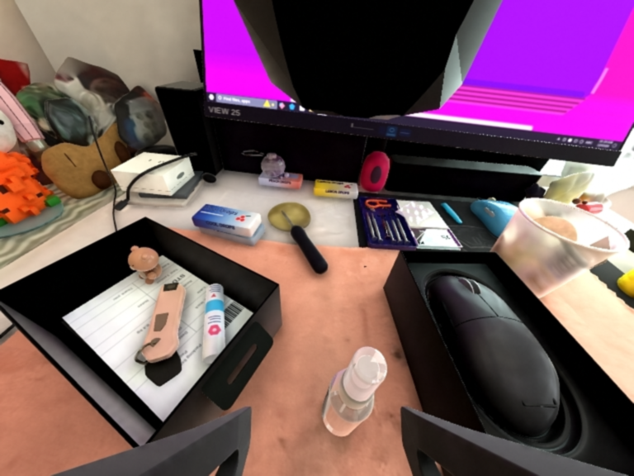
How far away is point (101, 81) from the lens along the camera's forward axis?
42.5 centimetres

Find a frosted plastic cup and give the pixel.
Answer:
(535, 240)

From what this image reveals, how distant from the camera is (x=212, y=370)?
138 mm

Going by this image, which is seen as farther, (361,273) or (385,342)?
(361,273)

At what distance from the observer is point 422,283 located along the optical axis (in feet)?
0.736

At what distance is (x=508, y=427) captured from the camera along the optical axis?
0.152 meters

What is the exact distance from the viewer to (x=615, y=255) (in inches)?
14.27

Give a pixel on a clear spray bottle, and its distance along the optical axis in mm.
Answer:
(333, 415), 143 mm

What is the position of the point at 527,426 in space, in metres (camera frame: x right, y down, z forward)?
(0.134, 0.120, 0.141)

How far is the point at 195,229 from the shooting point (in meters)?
0.337

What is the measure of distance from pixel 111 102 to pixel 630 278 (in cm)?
90.3

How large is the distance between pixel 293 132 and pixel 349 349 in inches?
14.63

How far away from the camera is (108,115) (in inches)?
17.25

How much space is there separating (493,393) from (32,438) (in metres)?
0.323

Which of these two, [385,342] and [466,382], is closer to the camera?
[466,382]

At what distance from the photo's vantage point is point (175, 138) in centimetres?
40.9

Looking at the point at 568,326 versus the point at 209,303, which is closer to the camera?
the point at 209,303

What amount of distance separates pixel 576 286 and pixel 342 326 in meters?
0.336

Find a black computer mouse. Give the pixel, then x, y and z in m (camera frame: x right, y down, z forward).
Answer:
(481, 337), at (0.122, 0.074, 0.163)

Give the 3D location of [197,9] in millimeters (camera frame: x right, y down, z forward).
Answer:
(-206, -394, 381)
